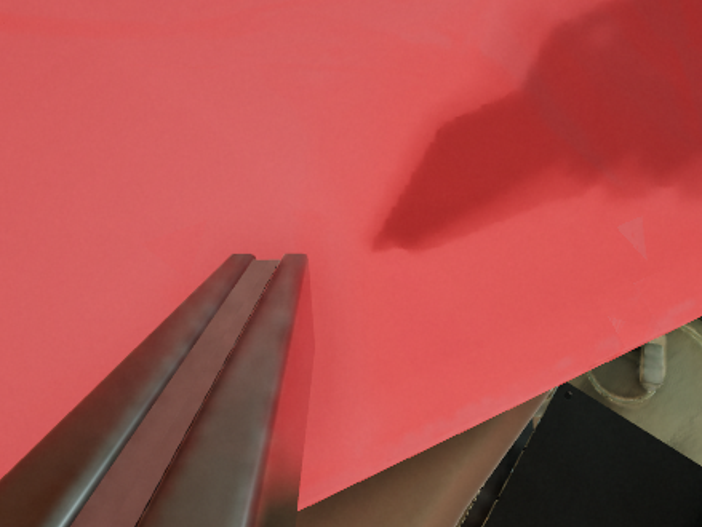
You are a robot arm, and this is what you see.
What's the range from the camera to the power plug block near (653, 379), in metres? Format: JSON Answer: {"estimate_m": 0.943}
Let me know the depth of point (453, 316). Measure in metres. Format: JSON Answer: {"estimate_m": 0.103}
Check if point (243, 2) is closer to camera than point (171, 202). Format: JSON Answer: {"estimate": false}
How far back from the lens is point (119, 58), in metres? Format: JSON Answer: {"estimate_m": 0.151}
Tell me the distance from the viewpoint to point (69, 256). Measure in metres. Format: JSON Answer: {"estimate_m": 0.119}
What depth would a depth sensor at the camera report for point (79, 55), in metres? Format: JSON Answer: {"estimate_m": 0.153}
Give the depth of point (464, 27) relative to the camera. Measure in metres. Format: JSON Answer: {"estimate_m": 0.146}
